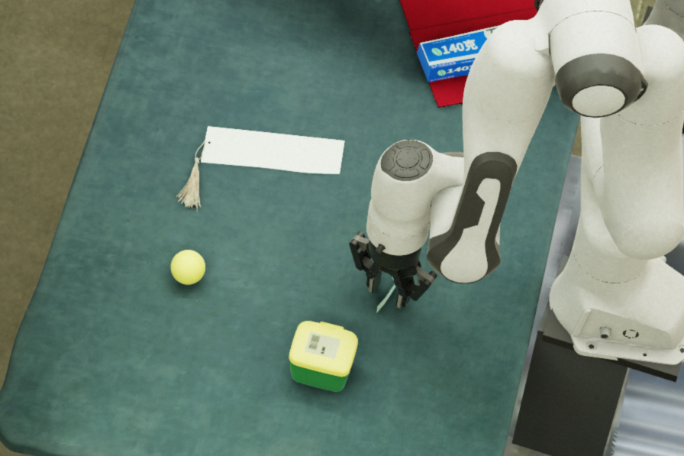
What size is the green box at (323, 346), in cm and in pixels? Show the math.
Actual size ≈ 9.2 cm
Opposite edges: (314, 386), (329, 323)
Apparent size = √((329 − 314)² + (386 − 323)²) = 65 px
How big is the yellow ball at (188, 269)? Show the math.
Actual size ≈ 5.1 cm
Opposite edges: (188, 249), (188, 284)
Apparent size = 284 − 249 = 35 px
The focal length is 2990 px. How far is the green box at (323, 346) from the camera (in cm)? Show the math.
Distance from the camera = focal length × actual size ÷ apparent size = 2990 × 9.2 ÷ 65 = 423.2 cm
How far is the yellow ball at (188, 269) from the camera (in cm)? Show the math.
Distance from the camera = focal length × actual size ÷ apparent size = 2990 × 5.1 ÷ 35 = 435.7 cm
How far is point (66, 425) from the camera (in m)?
4.212
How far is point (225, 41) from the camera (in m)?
4.613
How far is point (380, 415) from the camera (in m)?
4.255
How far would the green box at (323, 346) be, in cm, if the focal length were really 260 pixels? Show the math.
Distance from the camera = focal length × actual size ÷ apparent size = 260 × 9.2 ÷ 65 = 36.8 cm
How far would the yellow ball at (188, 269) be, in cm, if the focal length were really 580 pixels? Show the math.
Distance from the camera = focal length × actual size ÷ apparent size = 580 × 5.1 ÷ 35 = 84.5 cm
